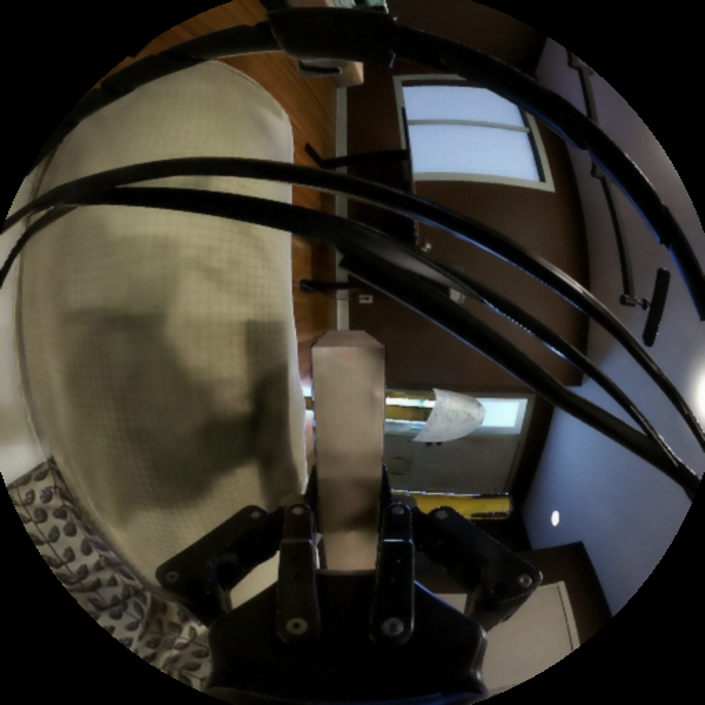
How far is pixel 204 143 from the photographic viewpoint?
0.106 m

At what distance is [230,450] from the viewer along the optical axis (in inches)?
5.83

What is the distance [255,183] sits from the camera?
0.145 m

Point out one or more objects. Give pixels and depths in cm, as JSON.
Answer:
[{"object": "white curved shell", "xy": [453, 409], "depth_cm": 88.1}, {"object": "book", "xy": [349, 393], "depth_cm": 10.2}]

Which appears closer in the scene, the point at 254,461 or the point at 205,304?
the point at 205,304

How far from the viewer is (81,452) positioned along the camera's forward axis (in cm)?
10.0

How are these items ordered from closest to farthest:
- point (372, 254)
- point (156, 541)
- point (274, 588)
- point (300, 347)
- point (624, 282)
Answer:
point (372, 254) → point (274, 588) → point (156, 541) → point (624, 282) → point (300, 347)

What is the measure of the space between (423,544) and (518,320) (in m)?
0.107

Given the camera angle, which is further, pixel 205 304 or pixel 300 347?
pixel 300 347

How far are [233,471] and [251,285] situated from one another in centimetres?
12.7

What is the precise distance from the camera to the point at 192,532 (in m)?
0.129

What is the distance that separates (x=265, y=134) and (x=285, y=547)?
27.5 cm

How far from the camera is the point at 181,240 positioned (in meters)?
0.114

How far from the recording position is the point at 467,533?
0.076 metres

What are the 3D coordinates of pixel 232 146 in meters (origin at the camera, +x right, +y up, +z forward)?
(-0.083, 0.141, 0.122)

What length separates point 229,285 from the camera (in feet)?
0.465

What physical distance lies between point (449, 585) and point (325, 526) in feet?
6.569

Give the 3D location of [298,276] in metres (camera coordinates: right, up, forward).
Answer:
(-0.346, 0.486, 1.555)
